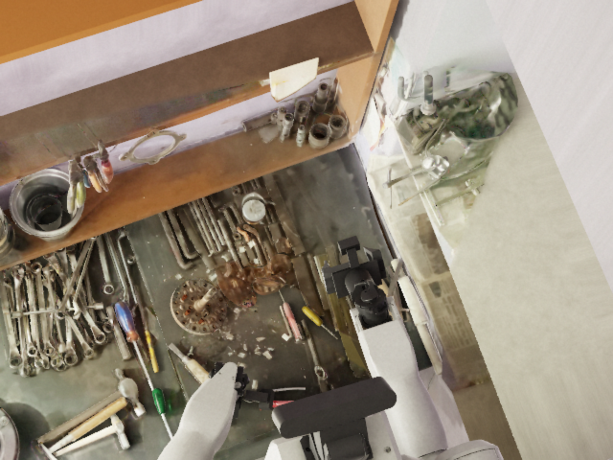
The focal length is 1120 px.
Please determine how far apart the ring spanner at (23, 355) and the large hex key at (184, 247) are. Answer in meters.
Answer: 0.44
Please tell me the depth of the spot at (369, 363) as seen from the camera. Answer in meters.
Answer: 2.28
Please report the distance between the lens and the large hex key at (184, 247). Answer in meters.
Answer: 2.67
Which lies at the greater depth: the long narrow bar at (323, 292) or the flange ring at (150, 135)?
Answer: long narrow bar
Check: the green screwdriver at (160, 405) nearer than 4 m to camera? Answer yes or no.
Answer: yes
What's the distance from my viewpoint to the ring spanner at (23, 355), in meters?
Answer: 2.52
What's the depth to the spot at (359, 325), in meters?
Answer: 2.29
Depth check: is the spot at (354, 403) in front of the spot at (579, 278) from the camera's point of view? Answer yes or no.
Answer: yes
